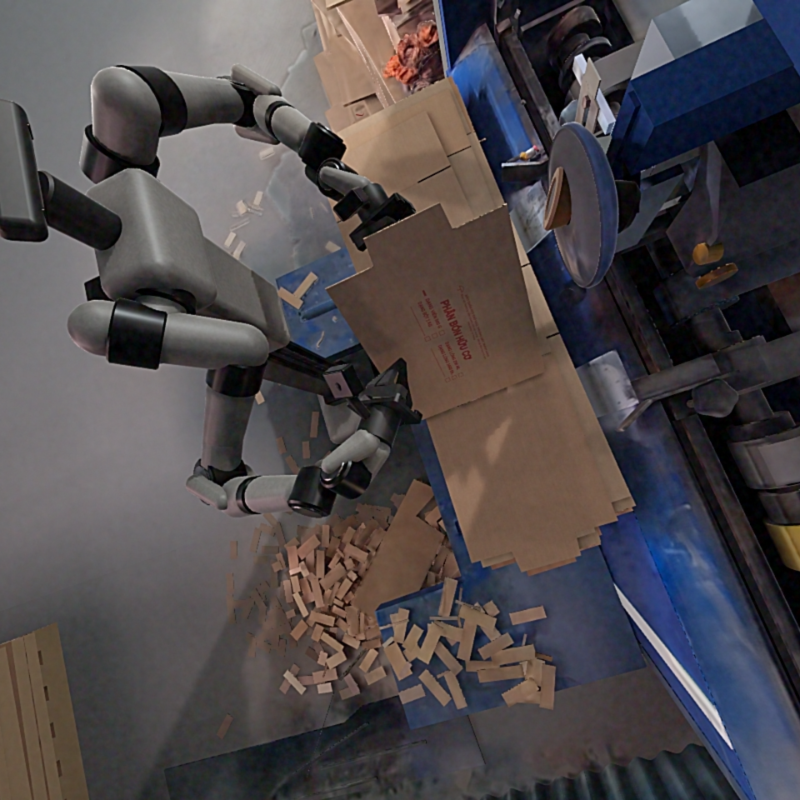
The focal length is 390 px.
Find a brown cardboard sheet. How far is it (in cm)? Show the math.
Position in the image: (492, 465)
Edges: (487, 395), (553, 563)
Size in the image = sqrt((553 - 487)^2 + (563 - 395)^2) = 180 px
Actual size: about 32.6 cm
Distance = focal length * actual size / size in the image = 390 * 32.6 / 180 = 70.6 cm
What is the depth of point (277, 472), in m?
1.924
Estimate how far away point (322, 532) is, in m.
1.839
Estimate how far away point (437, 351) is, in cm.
65.4
